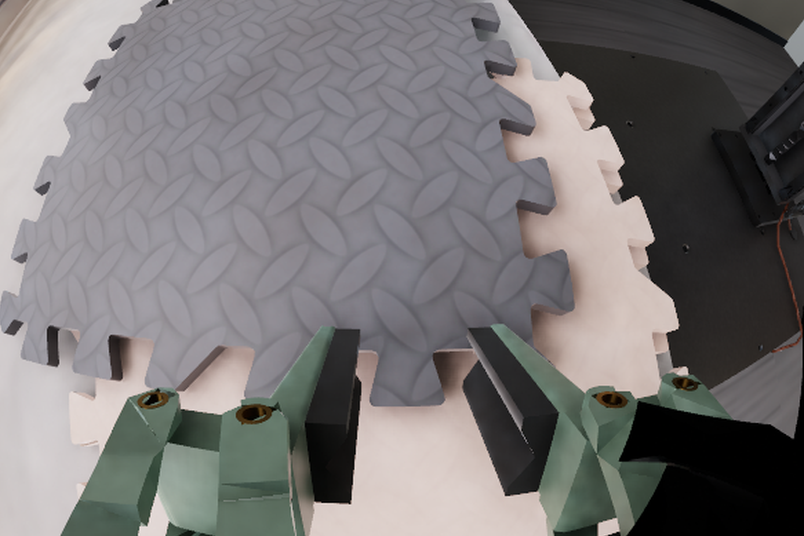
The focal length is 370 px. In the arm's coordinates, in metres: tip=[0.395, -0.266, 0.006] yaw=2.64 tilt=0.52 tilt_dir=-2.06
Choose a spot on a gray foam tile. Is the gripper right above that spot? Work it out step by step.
Gray foam tile: pixel (320, 153)
Going straight down, the gripper lands at: (409, 365)
Offset right in the image ≈ -0.037 m
Offset up in the image ≈ 0.090 m
Image right, in the arm's axes = (cos(yaw), sin(yaw)) = (cos(2.64), sin(2.64)) = (-0.877, 0.481)
Image up, in the arm's axes = (-sin(yaw), cos(yaw)) = (-0.481, -0.877)
Move = offset right · image right + offset up · image up = -0.037 · (-0.877, 0.481) + 0.090 · (-0.481, -0.877) = (-0.011, -0.097) m
New position = tip + move = (0.395, -0.266) + (-0.011, -0.097) = (0.384, -0.363) m
Length of the move = √((-0.011)² + (-0.097)²) = 0.098 m
Lined up (within 0.02 m)? 0.098 ≥ 0.02, so no
